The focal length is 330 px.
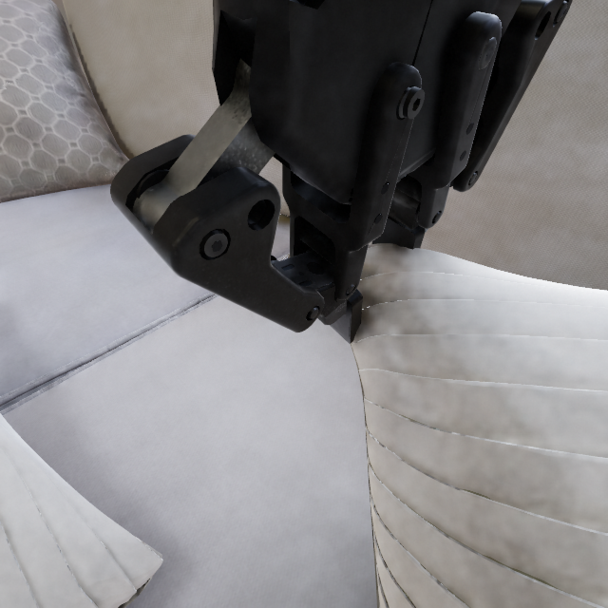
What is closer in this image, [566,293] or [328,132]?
[328,132]

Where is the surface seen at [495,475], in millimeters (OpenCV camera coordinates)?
(44, 39, 75)

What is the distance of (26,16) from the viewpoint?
0.737m

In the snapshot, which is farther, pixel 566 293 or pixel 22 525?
pixel 22 525

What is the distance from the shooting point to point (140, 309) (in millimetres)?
435

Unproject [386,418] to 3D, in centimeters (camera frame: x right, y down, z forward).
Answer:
(2.8, 3.8, 11.1)

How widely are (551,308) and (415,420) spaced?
48 millimetres

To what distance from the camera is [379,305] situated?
0.128 meters

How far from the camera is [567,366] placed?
0.076 meters

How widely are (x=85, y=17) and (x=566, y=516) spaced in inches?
43.15

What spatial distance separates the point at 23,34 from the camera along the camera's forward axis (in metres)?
0.719

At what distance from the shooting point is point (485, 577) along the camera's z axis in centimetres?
7.3

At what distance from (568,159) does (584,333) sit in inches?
9.33

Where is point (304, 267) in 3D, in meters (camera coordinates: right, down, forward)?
(0.000, -0.012, 0.106)

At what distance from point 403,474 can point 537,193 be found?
0.266m

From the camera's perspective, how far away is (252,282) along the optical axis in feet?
0.228

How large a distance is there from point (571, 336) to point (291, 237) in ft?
0.271

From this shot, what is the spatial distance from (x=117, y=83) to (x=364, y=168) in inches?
35.64

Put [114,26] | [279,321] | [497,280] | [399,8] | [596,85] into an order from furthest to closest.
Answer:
1. [114,26]
2. [596,85]
3. [497,280]
4. [279,321]
5. [399,8]

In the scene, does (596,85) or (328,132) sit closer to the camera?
(328,132)

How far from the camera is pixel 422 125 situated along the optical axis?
82 mm

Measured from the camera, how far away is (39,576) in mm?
152

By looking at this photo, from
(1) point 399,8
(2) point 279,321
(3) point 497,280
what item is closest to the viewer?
(1) point 399,8
